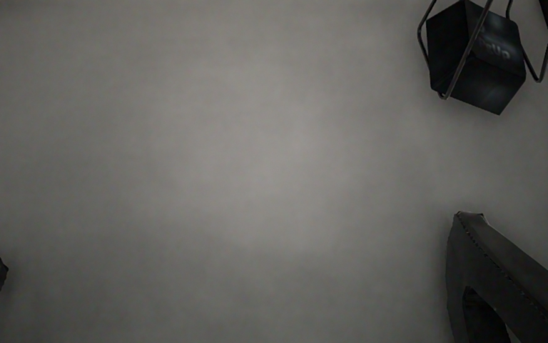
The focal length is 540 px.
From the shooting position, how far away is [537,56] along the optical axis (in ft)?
0.42

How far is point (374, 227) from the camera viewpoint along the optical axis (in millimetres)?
117

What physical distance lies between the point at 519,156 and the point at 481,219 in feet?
0.09

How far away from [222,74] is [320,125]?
0.03m

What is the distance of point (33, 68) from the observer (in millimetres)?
131

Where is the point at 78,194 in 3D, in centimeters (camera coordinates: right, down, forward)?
(-4.4, 0.5, 12.2)

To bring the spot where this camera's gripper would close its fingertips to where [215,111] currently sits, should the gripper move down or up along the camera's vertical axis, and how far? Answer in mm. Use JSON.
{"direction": "up", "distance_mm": 27}

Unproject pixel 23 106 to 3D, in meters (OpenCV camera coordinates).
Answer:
(-0.059, -0.015, 0.128)

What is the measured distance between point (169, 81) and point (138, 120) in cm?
1.2

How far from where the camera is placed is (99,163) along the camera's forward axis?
0.12 m

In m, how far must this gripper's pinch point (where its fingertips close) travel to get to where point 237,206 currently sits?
0.01

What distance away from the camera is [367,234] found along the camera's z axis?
117 mm

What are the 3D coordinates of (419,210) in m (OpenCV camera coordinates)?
(0.032, 0.008, 0.118)

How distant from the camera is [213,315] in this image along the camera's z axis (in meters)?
0.11

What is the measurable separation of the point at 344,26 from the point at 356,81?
15 millimetres

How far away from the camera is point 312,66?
12.8 cm

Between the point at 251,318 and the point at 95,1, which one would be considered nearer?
the point at 251,318

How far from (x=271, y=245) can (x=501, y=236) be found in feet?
0.15

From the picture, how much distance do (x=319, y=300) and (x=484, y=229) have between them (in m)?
0.04

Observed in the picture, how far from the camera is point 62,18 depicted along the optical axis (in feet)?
0.44

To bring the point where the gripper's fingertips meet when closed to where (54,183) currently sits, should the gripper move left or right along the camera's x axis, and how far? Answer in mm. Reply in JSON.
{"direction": "left", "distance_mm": 39}

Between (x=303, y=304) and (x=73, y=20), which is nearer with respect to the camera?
(x=303, y=304)

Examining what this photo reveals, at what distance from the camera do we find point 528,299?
7.6 centimetres

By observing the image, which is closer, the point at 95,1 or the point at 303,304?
the point at 303,304

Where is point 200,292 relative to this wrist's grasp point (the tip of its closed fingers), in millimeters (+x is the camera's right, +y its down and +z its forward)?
(-5, 13, 6)
